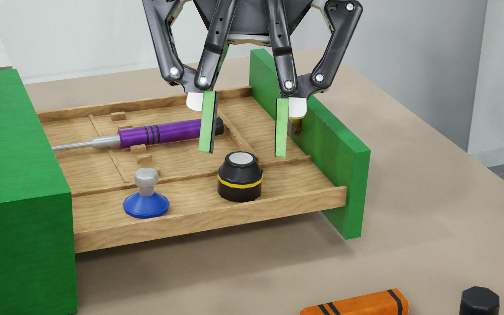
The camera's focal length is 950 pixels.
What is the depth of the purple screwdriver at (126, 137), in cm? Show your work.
True size ≈ 1.4 cm
Edges: (125, 128), (128, 148)
Size in the image = √((128 − 125)² + (148 − 128)²) = 20 px
Depth = focal length × true size / size in the image = 950 × 1.4 / 20 = 66.5 cm
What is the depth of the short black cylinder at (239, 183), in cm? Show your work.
True size ≈ 3.3 cm
Edges: (238, 202), (241, 151)
Size in the image = √((241 − 238)² + (202 − 151)²) = 51 px
Depth = focal length × true size / size in the image = 950 × 3.3 / 51 = 61.5 cm
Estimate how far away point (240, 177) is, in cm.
59.1
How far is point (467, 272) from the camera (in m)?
0.620
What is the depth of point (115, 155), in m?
0.646
